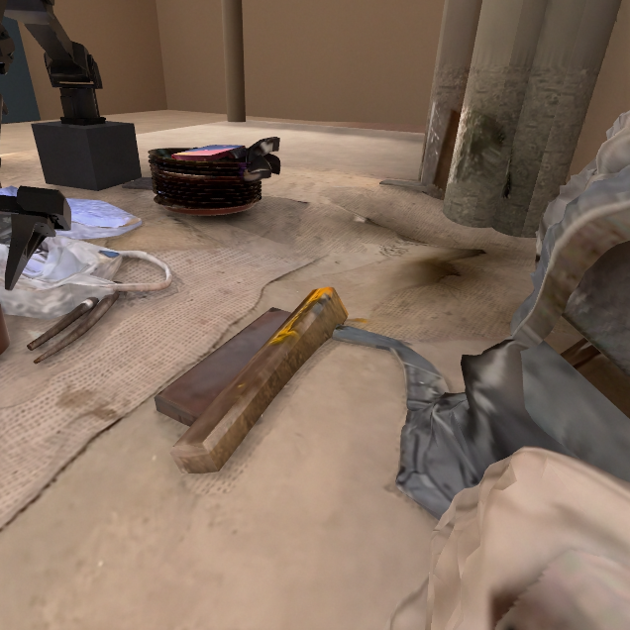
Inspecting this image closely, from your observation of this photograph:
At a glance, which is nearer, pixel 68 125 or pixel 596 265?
pixel 596 265

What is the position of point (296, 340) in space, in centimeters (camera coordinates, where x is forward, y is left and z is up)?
(44.8, 1.9, -2.6)

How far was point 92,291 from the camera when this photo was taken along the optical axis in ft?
1.777

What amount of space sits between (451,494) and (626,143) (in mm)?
239

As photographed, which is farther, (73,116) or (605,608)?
(73,116)

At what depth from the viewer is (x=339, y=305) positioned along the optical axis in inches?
20.56

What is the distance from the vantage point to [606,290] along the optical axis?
291 millimetres

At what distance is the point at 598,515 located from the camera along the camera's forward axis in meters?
0.118

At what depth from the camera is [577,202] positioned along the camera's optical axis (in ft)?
0.800

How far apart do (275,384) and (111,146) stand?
2.523 feet

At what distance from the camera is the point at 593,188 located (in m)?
0.241

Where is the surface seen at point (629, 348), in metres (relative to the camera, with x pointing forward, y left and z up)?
(0.301, -0.217, -0.023)

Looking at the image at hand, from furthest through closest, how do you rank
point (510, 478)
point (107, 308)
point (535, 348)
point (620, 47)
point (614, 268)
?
point (620, 47), point (107, 308), point (535, 348), point (614, 268), point (510, 478)

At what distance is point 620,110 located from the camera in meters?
0.779

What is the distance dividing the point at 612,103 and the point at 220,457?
889 mm

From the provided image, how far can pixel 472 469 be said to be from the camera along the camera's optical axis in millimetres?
307

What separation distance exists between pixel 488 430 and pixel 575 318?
10.6 centimetres

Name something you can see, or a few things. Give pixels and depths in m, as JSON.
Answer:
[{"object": "dark round plate", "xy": [198, 205], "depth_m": 0.735}, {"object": "thin dark brown rods", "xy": [98, 310], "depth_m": 0.529}, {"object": "mobile phone", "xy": [205, 157], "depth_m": 0.720}]
